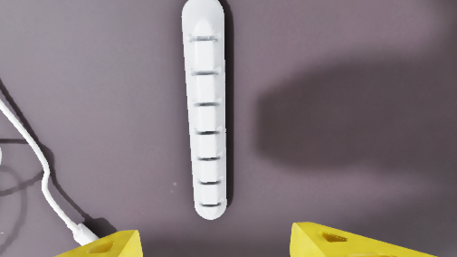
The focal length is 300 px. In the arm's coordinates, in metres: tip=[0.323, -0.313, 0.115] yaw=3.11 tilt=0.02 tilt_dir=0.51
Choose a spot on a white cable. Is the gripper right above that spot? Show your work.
White cable: at (88, 236)
Spot straight below the gripper: (211, 140)
Offset right in the image ≈ -0.075 m
Offset up in the image ≈ -0.062 m
Image right, in the arm's axes = (cos(yaw), sin(yaw)) = (cos(3.11), sin(3.11)) = (-1.000, 0.032)
Image up, in the arm's axes = (-sin(yaw), cos(yaw)) = (-0.032, -1.000)
Move = offset right × image right + offset up × image up = -0.075 × (-1.000, 0.032) + (-0.062) × (-0.032, -1.000) = (0.077, 0.060) m
Goal = tip + move = (0.323, -0.313) + (0.077, 0.060) = (0.400, -0.253) m
Length of the move = √(0.077² + 0.060²) = 0.098 m
Lined up (within 0.02 m)? 0.098 ≥ 0.02, so no
